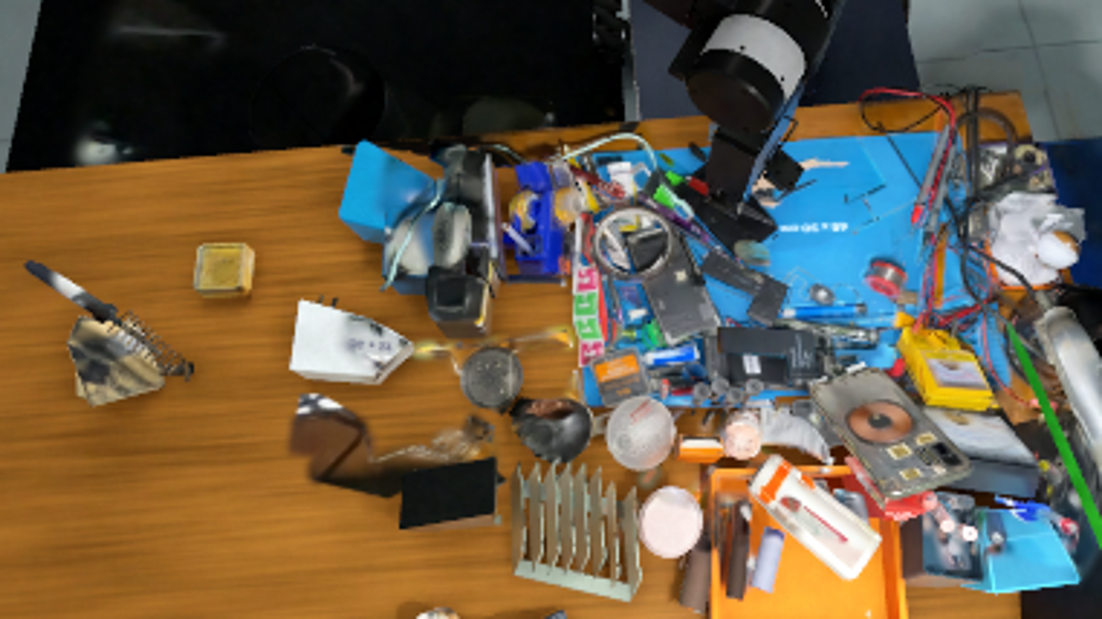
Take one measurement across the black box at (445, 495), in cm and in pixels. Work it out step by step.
Real span ≈ 8.9 cm
Edges: (402, 500), (497, 491)
Span in the image = √((497 − 402)² + (500 − 491)²) = 95 px
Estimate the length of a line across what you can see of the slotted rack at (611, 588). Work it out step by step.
Real span ≈ 12.0 cm
Edges: (512, 532), (635, 532)
Span in the image = 635 − 512 = 123 px
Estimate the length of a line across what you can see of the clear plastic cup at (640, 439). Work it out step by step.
Real span ≈ 6.8 cm
Edges: (640, 396), (640, 471)
Span in the image = 471 − 396 = 75 px
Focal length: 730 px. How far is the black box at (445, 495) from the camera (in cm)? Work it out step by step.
Distance = focal length × real span ÷ span in the image = 730 × 8.9 ÷ 95 = 68.4 cm
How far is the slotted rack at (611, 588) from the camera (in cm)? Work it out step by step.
Distance = focal length × real span ÷ span in the image = 730 × 12.0 ÷ 123 = 71.2 cm
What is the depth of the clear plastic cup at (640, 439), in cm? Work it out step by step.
Distance = focal length × real span ÷ span in the image = 730 × 6.8 ÷ 75 = 66.2 cm
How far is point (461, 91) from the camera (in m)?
1.569
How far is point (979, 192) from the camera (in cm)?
80.5
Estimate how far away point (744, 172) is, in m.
0.615
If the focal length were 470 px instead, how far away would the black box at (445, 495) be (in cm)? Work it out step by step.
Distance = focal length × real span ÷ span in the image = 470 × 8.9 ÷ 95 = 44.0 cm
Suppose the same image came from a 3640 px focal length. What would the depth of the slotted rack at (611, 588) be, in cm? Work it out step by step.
Distance = focal length × real span ÷ span in the image = 3640 × 12.0 ÷ 123 = 355.1 cm
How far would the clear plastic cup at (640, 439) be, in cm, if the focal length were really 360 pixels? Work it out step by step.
Distance = focal length × real span ÷ span in the image = 360 × 6.8 ÷ 75 = 32.6 cm
